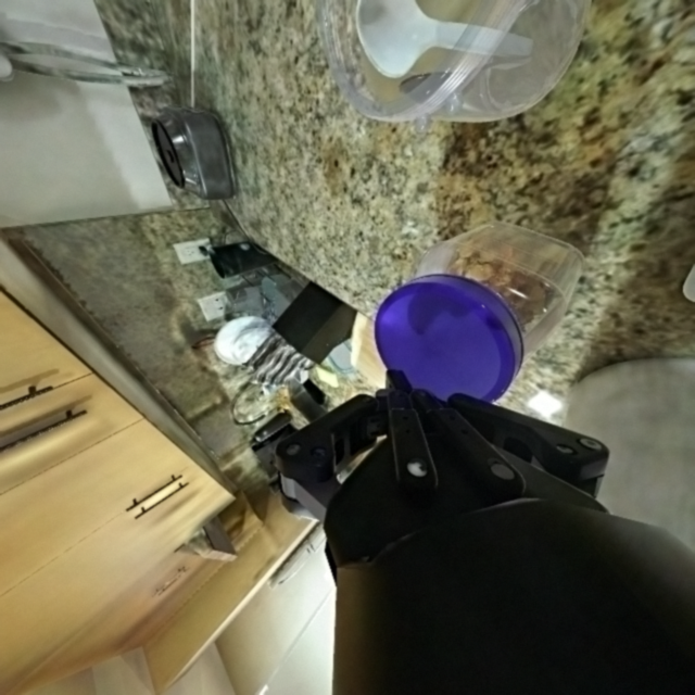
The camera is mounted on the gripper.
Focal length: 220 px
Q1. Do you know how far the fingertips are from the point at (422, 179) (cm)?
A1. approximately 26.5 cm

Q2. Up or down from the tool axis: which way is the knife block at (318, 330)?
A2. down

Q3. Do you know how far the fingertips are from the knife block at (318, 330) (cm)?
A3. approximately 38.7 cm

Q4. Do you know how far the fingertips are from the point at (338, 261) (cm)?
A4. approximately 34.5 cm

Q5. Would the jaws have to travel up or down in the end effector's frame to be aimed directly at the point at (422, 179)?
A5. up

